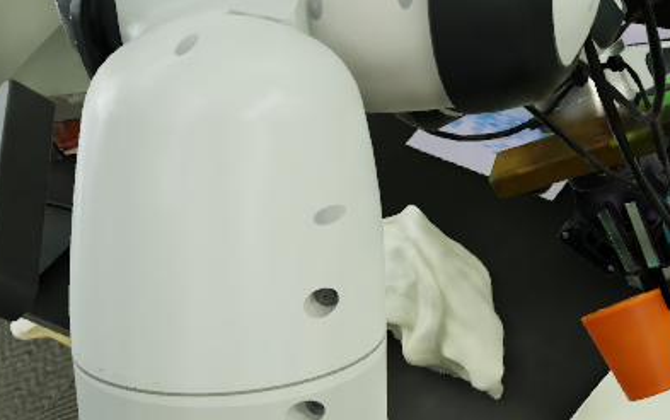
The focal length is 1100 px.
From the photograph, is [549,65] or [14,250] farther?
[14,250]

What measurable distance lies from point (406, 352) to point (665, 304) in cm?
29.2

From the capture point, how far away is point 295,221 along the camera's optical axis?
1.104 feet

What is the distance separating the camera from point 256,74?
0.335 metres

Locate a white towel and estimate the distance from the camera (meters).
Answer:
[437, 326], 1.107 meters

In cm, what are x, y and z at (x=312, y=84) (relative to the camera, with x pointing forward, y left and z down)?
(34.2, 0.7, -3.8)

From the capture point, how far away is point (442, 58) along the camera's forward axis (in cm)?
37.6

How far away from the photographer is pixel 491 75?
37.9 cm

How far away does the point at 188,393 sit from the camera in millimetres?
340

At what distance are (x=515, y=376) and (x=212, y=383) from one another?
802mm

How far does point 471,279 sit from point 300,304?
807 millimetres

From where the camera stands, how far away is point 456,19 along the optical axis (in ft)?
1.200

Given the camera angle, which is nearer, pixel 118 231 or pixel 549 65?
pixel 118 231

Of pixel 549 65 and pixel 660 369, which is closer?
pixel 549 65

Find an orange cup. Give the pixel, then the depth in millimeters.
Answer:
[643,352], 907 millimeters

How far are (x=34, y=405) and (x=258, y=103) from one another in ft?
6.929

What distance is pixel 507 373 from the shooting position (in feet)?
3.634

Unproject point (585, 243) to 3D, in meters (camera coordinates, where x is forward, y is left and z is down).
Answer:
(0.928, -0.213, 0.028)

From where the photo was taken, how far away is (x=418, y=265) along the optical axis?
3.705 ft
